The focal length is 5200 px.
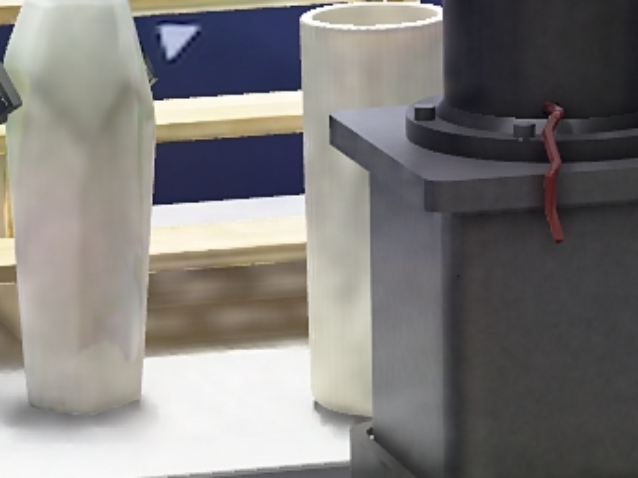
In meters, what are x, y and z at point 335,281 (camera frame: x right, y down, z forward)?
(0.009, 0.022, 2.646)

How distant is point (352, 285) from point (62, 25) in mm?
198

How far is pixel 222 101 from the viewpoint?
290.5cm

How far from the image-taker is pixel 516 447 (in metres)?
2.272

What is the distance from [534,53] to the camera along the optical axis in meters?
2.266

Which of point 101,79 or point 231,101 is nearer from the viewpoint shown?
point 101,79

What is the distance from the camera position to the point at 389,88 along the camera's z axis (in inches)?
103.02

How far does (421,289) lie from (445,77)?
0.096 metres

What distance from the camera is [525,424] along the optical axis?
227.1cm

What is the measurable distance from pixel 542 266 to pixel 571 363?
4.6cm

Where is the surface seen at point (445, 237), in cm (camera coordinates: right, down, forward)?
(5.5, -0.1, 225.5)

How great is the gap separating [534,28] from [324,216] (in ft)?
1.308

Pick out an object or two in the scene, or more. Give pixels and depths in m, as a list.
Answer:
- white faceted vase (82, 49): 2.628 m

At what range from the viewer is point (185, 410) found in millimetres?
2677

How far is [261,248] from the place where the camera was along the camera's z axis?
9.192ft

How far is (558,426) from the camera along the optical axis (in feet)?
7.466
